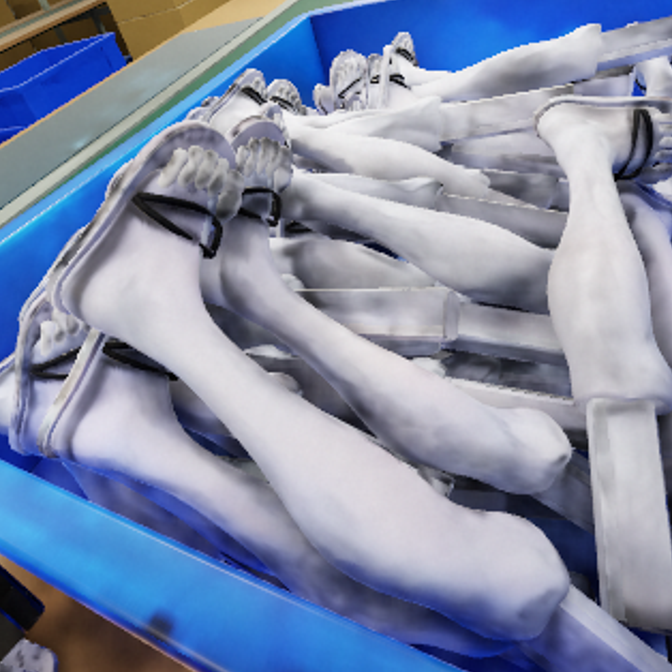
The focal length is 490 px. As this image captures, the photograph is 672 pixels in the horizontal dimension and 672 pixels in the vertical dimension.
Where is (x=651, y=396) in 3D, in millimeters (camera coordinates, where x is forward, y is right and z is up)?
(204, 123, -24)

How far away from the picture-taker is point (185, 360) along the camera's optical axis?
164 mm

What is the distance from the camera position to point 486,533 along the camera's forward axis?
6.06 inches

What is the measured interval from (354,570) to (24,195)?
0.914 metres

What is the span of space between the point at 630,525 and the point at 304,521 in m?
0.124

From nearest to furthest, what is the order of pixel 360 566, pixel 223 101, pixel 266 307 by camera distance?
pixel 360 566 < pixel 266 307 < pixel 223 101

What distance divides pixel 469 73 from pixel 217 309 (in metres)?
0.325

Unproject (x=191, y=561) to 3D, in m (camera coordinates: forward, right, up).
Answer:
(0.136, -0.043, -0.065)

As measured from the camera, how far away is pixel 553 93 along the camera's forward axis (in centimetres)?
33.1

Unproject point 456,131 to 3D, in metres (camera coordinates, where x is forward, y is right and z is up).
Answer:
(0.351, 0.080, 0.142)

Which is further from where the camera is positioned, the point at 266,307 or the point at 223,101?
the point at 223,101

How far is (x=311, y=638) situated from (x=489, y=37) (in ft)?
2.112

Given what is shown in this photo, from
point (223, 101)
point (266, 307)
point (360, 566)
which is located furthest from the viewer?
point (223, 101)

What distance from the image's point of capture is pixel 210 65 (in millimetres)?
1171

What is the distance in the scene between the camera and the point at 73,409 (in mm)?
200

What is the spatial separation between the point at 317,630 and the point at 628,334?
170 mm

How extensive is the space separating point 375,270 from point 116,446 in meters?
0.173

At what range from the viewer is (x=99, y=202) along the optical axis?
390mm

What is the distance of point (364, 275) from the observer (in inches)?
11.63

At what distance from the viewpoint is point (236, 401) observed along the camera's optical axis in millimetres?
158

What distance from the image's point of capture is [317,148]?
0.336 metres
